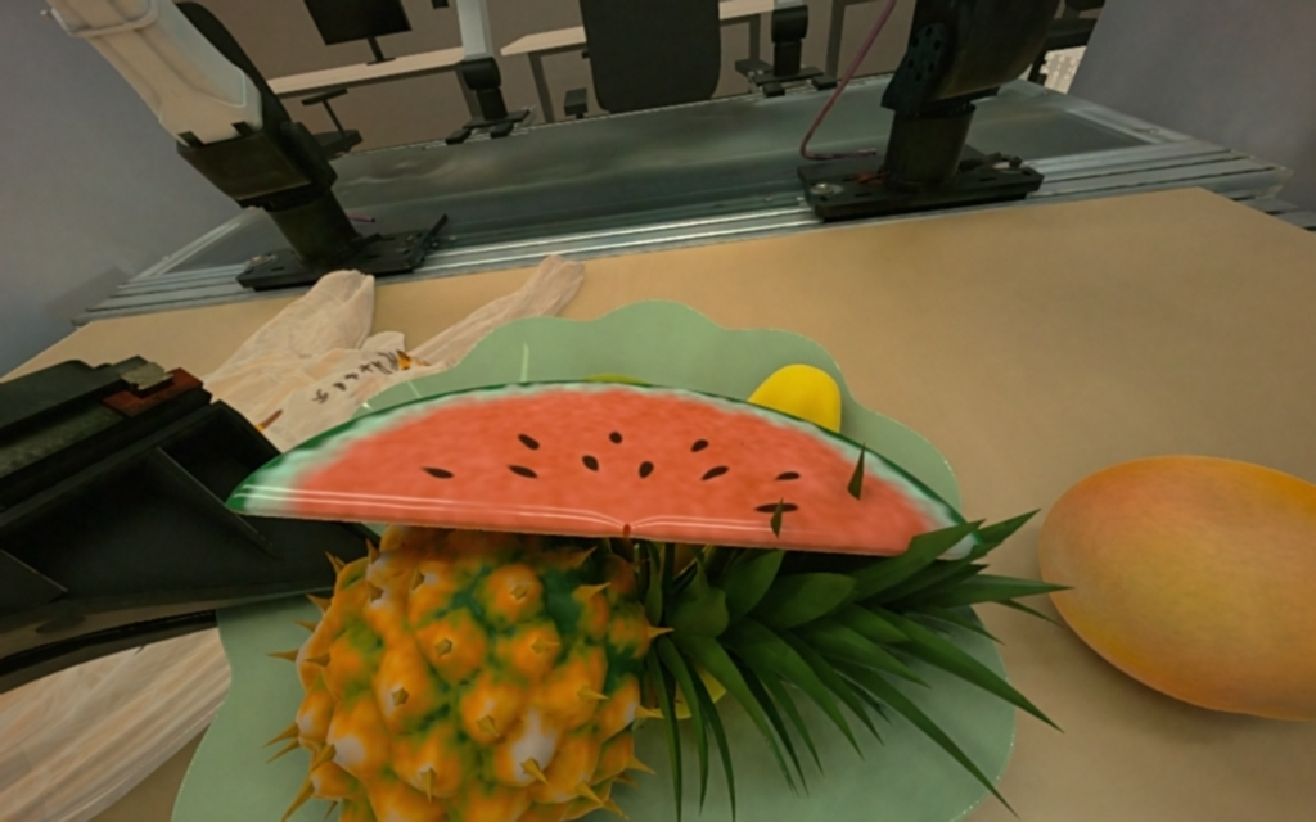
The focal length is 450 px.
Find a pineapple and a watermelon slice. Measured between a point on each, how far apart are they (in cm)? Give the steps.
Pineapple: pixel (400, 690), depth ≈ 8.5 cm
Watermelon slice: pixel (489, 477), depth ≈ 9.7 cm
Gap across the image ≈ 4.1 cm
Depth gap = 9.7 - 8.5 = 1.2 cm
Distance = sqrt(gap across the image^2 + depth gap^2) = sqrt(4.1^2 + 1.2^2) = 4.3 cm
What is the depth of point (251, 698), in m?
0.129
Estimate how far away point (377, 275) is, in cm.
48.1
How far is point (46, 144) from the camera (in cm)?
50.2
